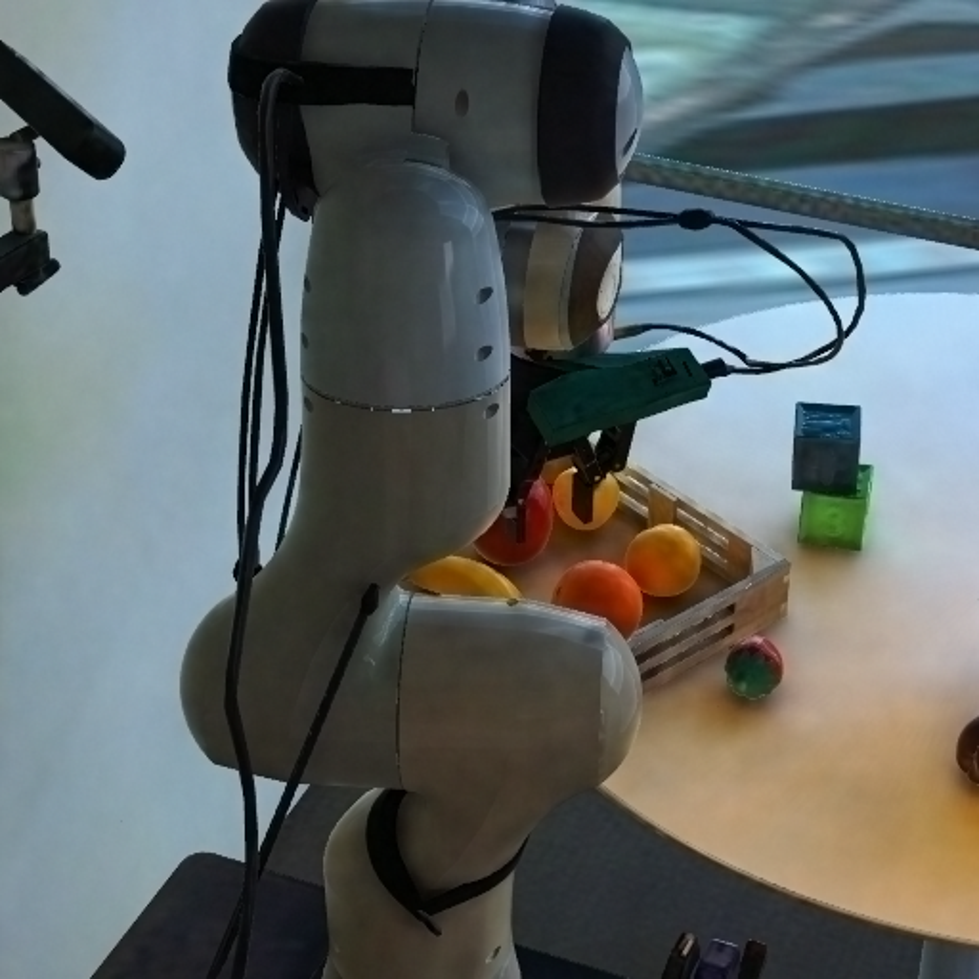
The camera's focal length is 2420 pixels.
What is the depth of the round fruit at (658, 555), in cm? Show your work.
True size: about 5.9 cm
Edges: (638, 535), (690, 586)
Apparent size = sqrt((690 - 638)^2 + (586 - 535)^2) = 73 px
Depth = focal length * true size / apparent size = 2420 * 5.9 / 73 = 195.6 cm
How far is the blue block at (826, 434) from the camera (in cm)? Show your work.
True size: about 7.5 cm
Edges: (823, 491), (829, 403)
Apparent size = sqrt((829 - 823)^2 + (491 - 403)^2) = 88 px
Depth = focal length * true size / apparent size = 2420 * 7.5 / 88 = 206.2 cm
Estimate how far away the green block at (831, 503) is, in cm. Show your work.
True size: about 5.7 cm
Edges: (801, 500), (869, 508)
Apparent size = sqrt((869 - 801)^2 + (508 - 500)^2) = 68 px
Depth = focal length * true size / apparent size = 2420 * 5.7 / 68 = 202.9 cm
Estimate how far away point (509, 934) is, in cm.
144.4
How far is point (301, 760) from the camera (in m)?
1.251
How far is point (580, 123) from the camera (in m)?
1.235
